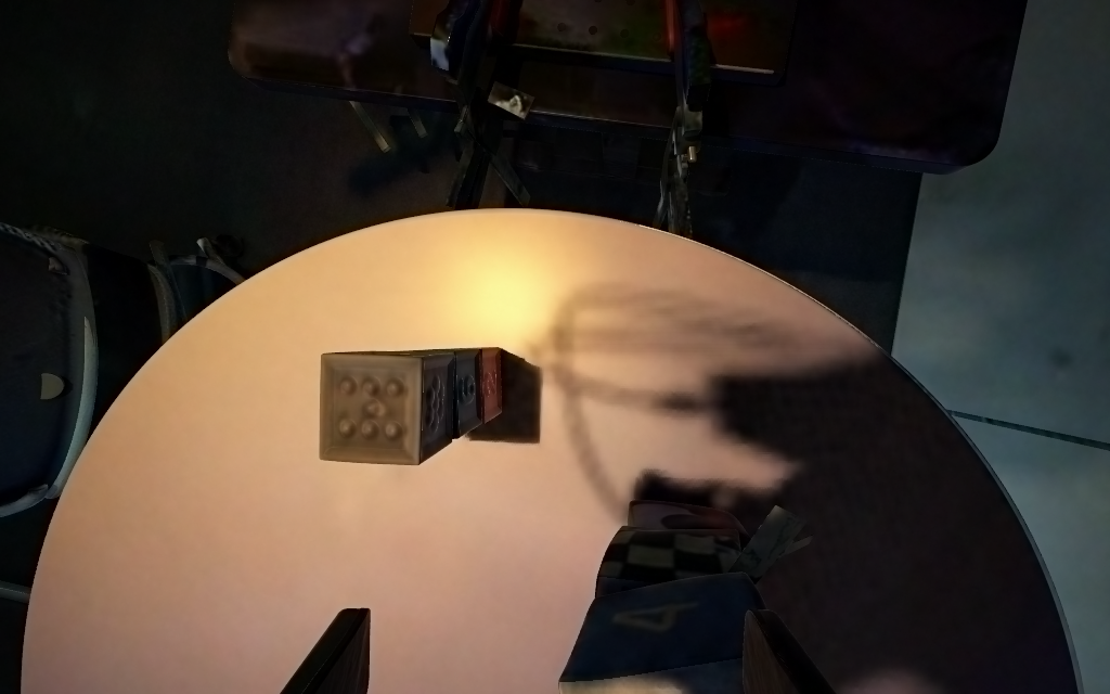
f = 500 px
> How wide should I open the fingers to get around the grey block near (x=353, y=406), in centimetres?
roughly 7.4 centimetres
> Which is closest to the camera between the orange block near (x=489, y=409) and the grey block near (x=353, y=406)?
the grey block
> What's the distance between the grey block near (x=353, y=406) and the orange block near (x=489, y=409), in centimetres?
roughly 13.5 centimetres
